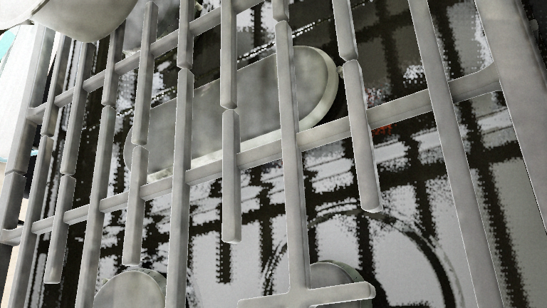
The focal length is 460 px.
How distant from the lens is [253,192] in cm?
38.7

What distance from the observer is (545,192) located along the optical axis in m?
0.211

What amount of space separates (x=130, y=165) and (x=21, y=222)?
6.74 inches

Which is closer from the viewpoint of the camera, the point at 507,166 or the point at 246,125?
the point at 507,166

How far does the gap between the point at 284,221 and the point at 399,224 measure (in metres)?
0.094

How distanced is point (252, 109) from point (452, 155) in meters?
0.186

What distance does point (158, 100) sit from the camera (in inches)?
19.63

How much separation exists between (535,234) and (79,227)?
432 mm

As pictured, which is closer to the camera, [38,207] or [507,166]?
[507,166]

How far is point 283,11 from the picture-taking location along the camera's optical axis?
0.350m

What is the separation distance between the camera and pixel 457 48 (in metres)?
0.324

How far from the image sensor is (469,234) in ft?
0.730

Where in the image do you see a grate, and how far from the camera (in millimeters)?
[524, 72], 235 millimeters

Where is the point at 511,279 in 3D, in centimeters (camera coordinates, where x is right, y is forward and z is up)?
(13.7, 26.3, -7.2)

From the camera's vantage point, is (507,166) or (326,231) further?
(326,231)

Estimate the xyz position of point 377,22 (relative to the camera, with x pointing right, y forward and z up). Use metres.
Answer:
(0.085, 0.372, 0.107)

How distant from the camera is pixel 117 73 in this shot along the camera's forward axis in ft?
1.528

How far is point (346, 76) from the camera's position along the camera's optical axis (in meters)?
0.297
